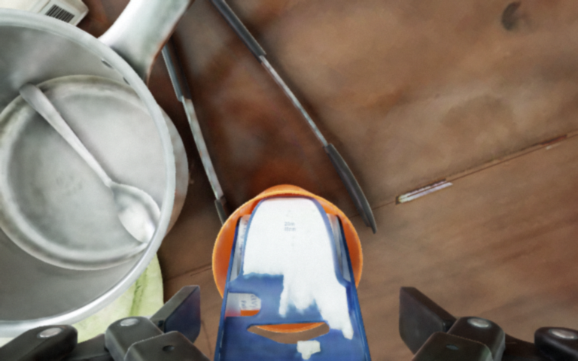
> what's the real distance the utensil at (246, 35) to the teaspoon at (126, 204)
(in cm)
14 centimeters
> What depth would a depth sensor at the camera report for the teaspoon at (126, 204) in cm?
22 centimeters
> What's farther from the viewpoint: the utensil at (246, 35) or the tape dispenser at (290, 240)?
the utensil
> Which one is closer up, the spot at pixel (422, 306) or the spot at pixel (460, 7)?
the spot at pixel (422, 306)
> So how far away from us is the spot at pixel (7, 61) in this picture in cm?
17 centimeters
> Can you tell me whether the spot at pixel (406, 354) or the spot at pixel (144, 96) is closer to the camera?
the spot at pixel (144, 96)
